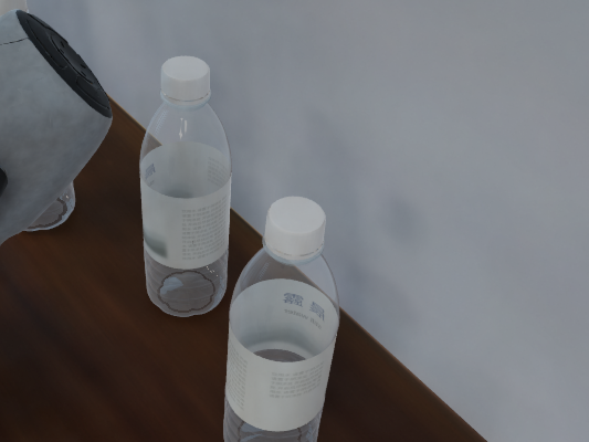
| pixel column 42, row 136 z-depth | 38.2 centimeters. |
| pixel column 287, row 204/pixel column 168, row 250 farther from lens | Pixel column 168, row 250. |
| camera range to the water bottle at column 295, row 308 | 42.4 centimeters. |
| pixel column 2, row 228 depth (from camera) | 41.3 centimeters. |
| camera-nearest of pixel column 19, row 111 and pixel column 260, row 390 | Pixel column 19, row 111. |
| the water bottle at column 295, row 308–pixel column 19, row 111 distance | 16.9 centimeters. |
| camera range to pixel column 91, row 120 | 39.5 centimeters. |
